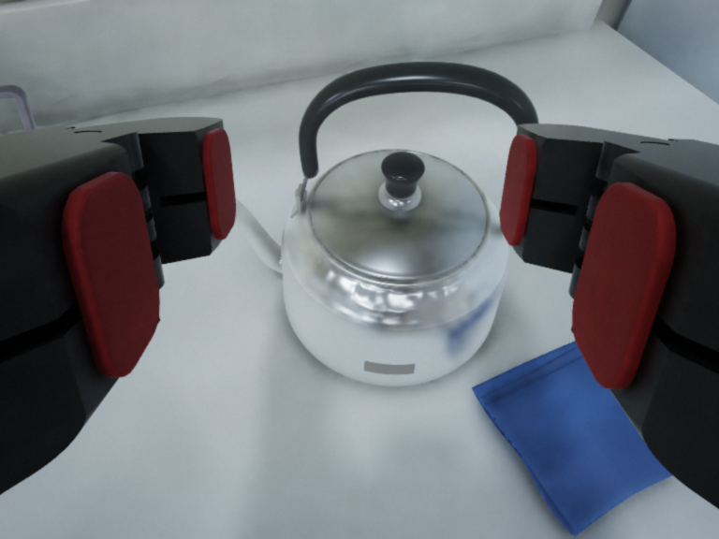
In the actual world, the silver kettle located at (x=411, y=313) is how far from the purple mug located at (x=23, y=109)?
1) 65.8 centimetres 2) 37.1 centimetres 3) 116.7 centimetres

2) 37.1 centimetres

In the actual world, the surface at (x=344, y=168) is how far from the surface at (x=520, y=406)?
1) 8.7 centimetres 2) 13.0 centimetres 3) 19.2 centimetres

3) 19.2 centimetres

In the actual world, the surface at (x=481, y=284) is how far from the surface at (x=679, y=70)?
1) 30.1 centimetres 2) 17.0 centimetres 3) 93.8 centimetres 4) 53.1 centimetres

4) 53.1 centimetres

In the actual world, the surface at (x=679, y=473) is how far from the surface at (x=547, y=393)?
1) 24.1 centimetres 2) 15.9 centimetres 3) 10.5 centimetres

1) 24.1 centimetres

Looking at this photo, what's the depth of the purple mug located at (x=23, y=109)?
1) 54.5 centimetres 2) 36.6 centimetres

2) 36.6 centimetres

Quick sanity check: the surface at (x=513, y=229) more than 7 centimetres out from the camera?
1) No 2) Yes

2) Yes

